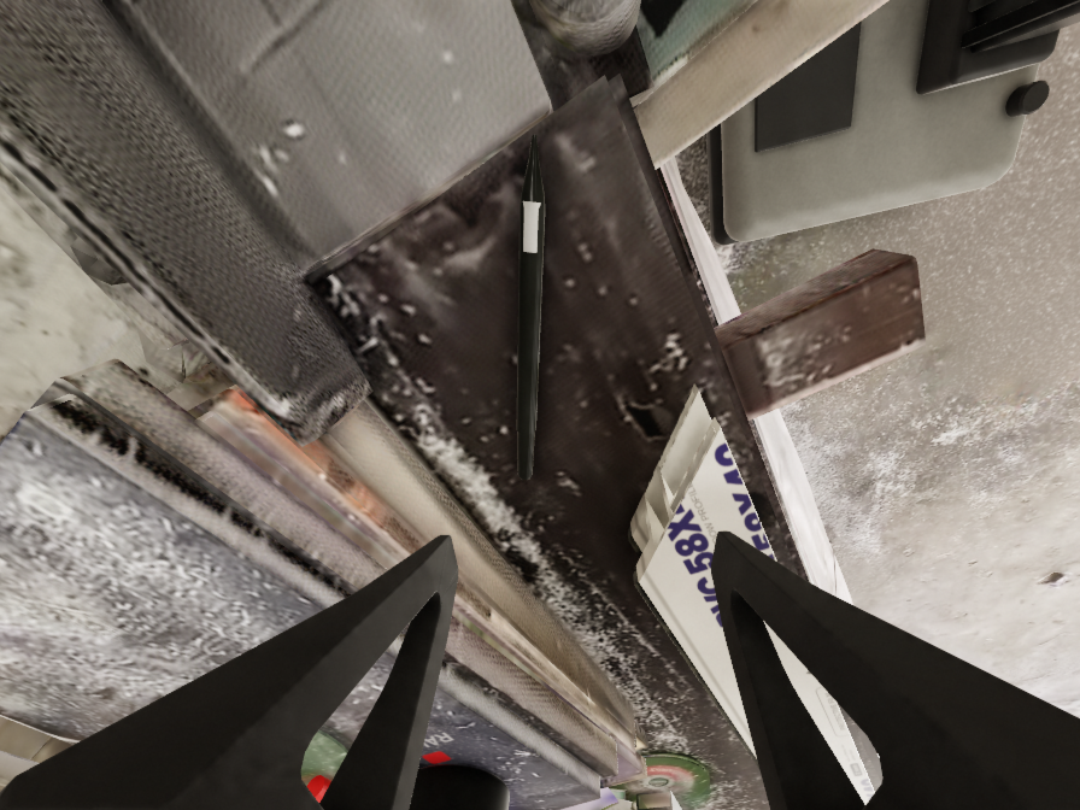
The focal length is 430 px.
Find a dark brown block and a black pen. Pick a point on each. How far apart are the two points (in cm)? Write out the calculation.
Dark brown block: pixel (878, 300), depth ≈ 17.6 cm
Black pen: pixel (526, 379), depth ≈ 17.2 cm
Gap in the image plane ≈ 14.9 cm
Depth gap = 17.6 - 17.2 = 0.4 cm
Distance = sqrt(gap in the image plane^2 + depth gap^2) = sqrt(14.9^2 + 0.4^2) = 14.9 cm
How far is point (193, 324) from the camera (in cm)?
11.5
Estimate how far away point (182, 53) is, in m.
0.131
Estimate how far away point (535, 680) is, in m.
0.224
